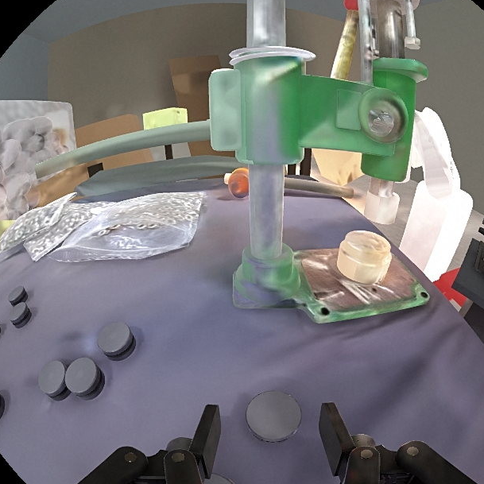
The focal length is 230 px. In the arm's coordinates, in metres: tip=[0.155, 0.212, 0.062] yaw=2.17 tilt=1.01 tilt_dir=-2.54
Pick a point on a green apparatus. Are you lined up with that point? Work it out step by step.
Green apparatus: at (250, 95)
Where the gripper would land if lowered vertically: (269, 419)
Error right in the image: about -0.012 m
Error up in the image: about 0.119 m
Image right, in the arm's axes = (cos(yaw), sin(yaw)) = (cos(2.17), sin(2.17)) = (-0.564, 0.826)
Image up, in the arm's axes = (-sin(yaw), cos(yaw)) = (-0.826, -0.564)
Move = error right * image right + error up * image up = -0.012 * (-0.564, 0.826) + 0.119 * (-0.826, -0.564) = (-0.092, -0.077) m
New position = tip + move = (0.155, 0.212) + (-0.092, -0.077) = (0.063, 0.135) m
Distance to move = sqrt((-0.092)^2 + (-0.077)^2) = 0.120 m
Lined up (within 0.02 m)? 0.120 >= 0.02, so no
